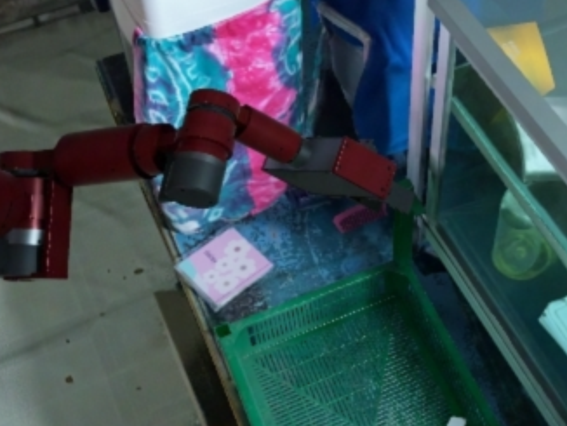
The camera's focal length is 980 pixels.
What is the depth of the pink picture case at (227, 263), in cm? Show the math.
Physical size ≈ 10.9 cm
Edge pixels: (195, 288), (253, 245)
Size in pixels = √((253 − 195)² + (288 − 245)²) = 72 px
Depth = focal length × physical size ÷ size in pixels = 980 × 10.9 ÷ 72 = 148.4 cm
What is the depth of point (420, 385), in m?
1.356
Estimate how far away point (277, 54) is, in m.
1.321
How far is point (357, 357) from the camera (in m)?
1.382
